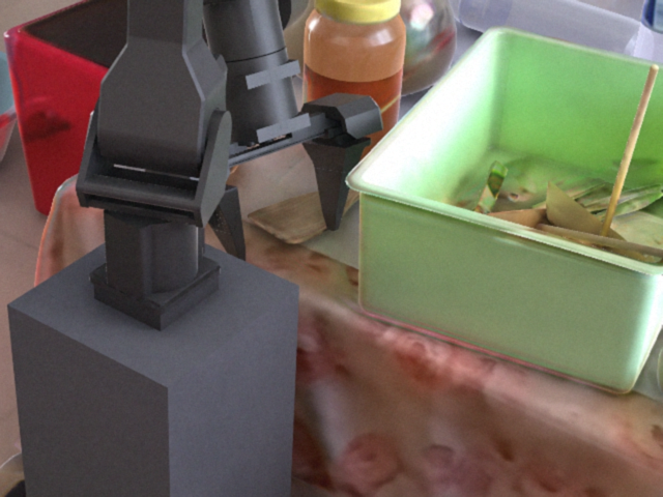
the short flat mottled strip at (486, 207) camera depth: 45.8 inches
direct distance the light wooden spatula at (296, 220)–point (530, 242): 10.0 inches
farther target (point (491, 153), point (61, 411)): point (491, 153)
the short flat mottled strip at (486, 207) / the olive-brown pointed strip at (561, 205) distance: 2.6 inches
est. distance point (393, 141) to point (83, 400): 11.5 inches
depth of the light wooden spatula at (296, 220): 45.4 inches
